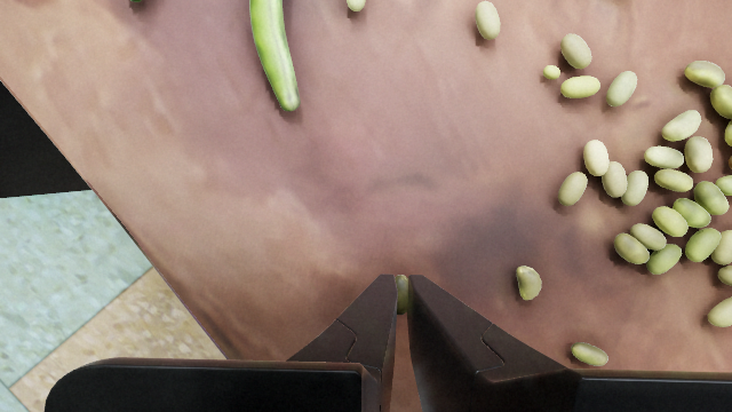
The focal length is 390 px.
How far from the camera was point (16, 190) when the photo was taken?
0.375 metres

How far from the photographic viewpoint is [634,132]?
0.125 m

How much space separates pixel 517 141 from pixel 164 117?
0.115 meters

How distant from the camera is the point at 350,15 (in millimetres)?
123

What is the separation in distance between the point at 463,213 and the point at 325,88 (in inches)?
2.39

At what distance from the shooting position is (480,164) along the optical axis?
12.7 cm

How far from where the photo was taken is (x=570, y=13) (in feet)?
0.401

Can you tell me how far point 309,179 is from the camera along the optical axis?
0.419 ft

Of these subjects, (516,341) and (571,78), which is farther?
(571,78)

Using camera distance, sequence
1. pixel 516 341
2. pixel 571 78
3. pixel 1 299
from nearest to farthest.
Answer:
pixel 516 341 → pixel 571 78 → pixel 1 299

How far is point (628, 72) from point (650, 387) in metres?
0.117

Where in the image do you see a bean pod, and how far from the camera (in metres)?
(268, 21), 0.114 metres

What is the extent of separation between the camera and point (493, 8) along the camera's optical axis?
0.384ft

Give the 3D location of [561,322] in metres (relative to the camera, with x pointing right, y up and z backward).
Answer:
(0.066, -0.039, -0.131)

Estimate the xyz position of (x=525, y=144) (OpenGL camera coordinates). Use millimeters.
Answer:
(52, 20, -126)

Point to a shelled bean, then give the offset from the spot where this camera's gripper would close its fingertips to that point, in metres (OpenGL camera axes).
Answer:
(681,227), offset (0.090, 0.018, -0.013)

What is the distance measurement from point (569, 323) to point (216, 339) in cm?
12.0

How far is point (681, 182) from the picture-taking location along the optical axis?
120 mm
